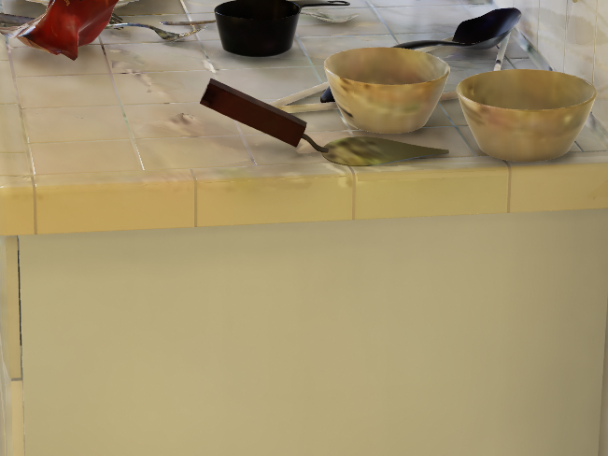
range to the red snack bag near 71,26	276 cm.
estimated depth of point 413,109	254 cm.
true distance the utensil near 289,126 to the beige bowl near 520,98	25 cm.
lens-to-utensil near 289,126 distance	249 cm.
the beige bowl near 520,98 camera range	257 cm.
